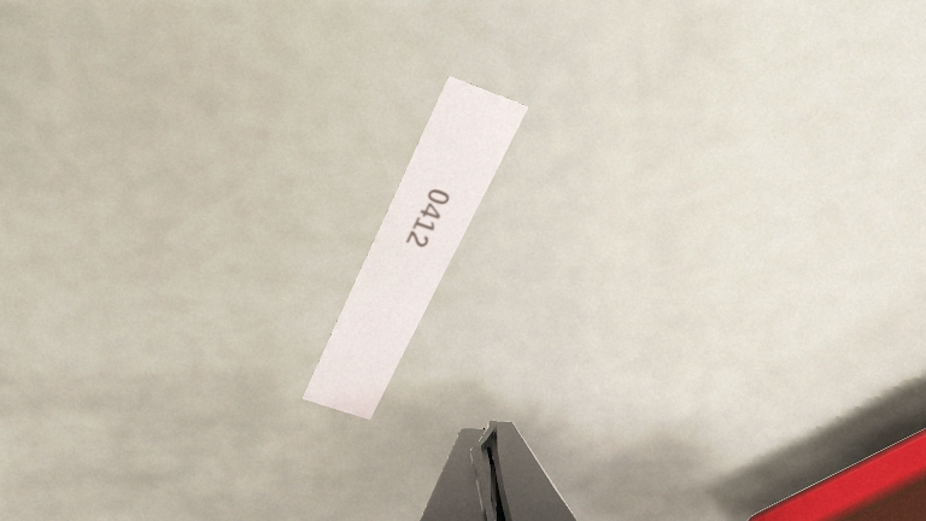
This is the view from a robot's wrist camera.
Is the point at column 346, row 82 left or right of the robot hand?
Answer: The answer is left.
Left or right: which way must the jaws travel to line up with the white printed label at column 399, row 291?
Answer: I'm going with left.
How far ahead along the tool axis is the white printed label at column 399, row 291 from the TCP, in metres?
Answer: About 0.025 metres, forward only.
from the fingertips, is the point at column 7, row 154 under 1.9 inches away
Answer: No
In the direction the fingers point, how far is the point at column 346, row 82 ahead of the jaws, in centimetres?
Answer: About 2.4 centimetres along the axis.
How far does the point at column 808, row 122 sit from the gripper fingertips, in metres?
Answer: approx 0.066 metres
